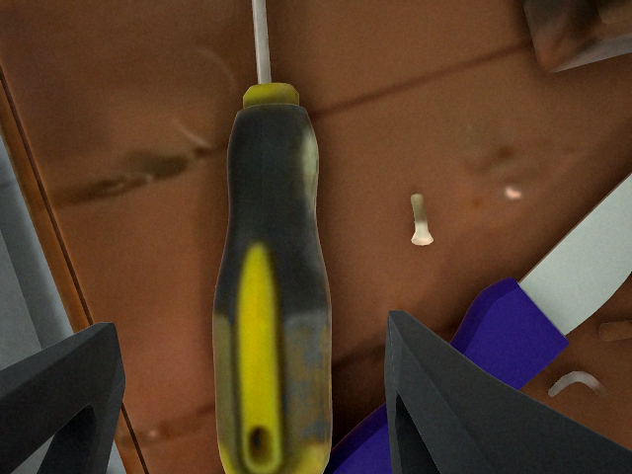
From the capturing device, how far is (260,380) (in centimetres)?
12.2

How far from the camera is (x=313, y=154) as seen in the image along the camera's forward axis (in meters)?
0.134

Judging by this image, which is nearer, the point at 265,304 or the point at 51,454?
the point at 51,454

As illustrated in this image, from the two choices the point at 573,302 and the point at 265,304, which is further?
the point at 573,302

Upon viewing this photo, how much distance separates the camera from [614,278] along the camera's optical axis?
0.482ft

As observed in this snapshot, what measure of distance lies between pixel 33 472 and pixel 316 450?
0.357m

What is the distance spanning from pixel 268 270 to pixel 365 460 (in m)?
0.051

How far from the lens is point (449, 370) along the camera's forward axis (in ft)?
0.231

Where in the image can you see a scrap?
[557,384]

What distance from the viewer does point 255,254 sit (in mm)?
126

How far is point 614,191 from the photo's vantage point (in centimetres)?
14.2

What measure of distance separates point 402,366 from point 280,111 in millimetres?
68

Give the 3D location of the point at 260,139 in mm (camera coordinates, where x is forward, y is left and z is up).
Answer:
(129, 12, 21)

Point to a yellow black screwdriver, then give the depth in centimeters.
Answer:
[249, 358], 12.3 centimeters

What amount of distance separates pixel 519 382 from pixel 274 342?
62 millimetres

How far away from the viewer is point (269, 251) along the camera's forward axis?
12.6 centimetres

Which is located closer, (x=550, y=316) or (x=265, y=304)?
(x=265, y=304)

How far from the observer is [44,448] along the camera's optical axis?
1.410 feet

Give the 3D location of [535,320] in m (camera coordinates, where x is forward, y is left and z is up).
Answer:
(0.140, -0.051, -0.019)
